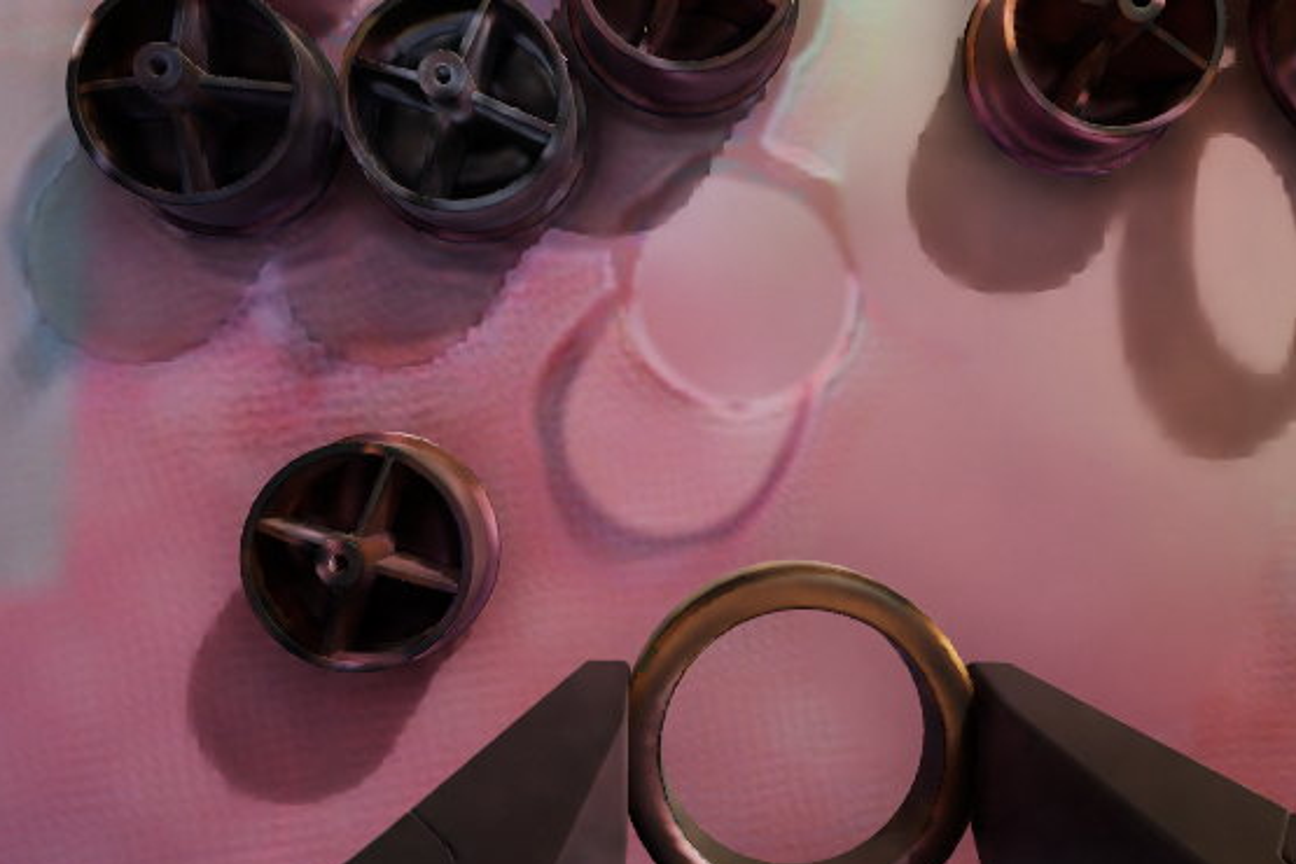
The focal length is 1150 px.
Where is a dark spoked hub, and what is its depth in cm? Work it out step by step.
Pixel: (493, 117)
Endpoints: (340, 122), (587, 122)
Span in pixels = 587 - 340 = 247 px
True span ≈ 2.9 cm
Depth = focal length * true span / span in pixels = 1150 * 2.9 / 247 = 13.5 cm
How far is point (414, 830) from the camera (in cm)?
7.1
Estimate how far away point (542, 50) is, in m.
0.132
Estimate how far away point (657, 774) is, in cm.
10.1
